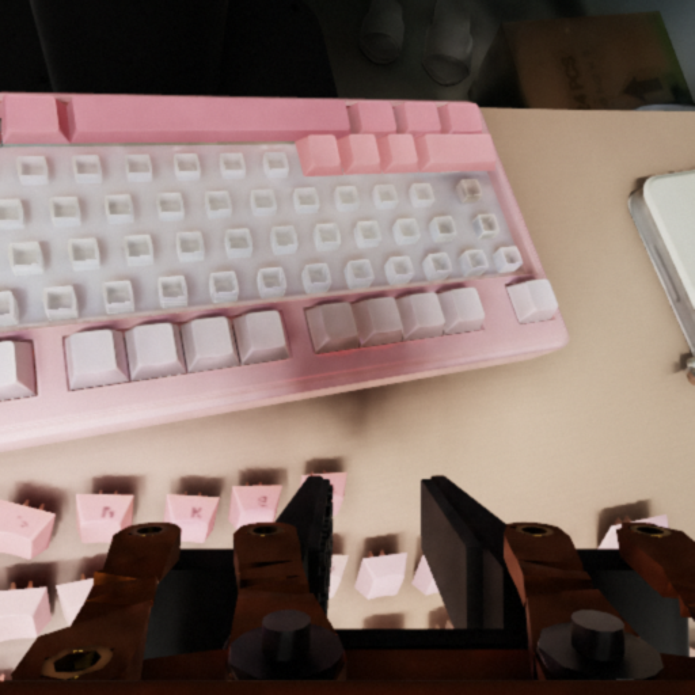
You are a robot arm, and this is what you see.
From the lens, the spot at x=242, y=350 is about 20 cm away.
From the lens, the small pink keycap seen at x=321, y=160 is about 24 cm away.
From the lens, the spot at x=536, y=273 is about 26 cm away.
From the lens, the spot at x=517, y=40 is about 111 cm away.
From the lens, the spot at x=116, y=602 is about 7 cm away.
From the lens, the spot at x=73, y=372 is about 18 cm away.
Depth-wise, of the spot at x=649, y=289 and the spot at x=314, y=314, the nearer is the spot at x=314, y=314.
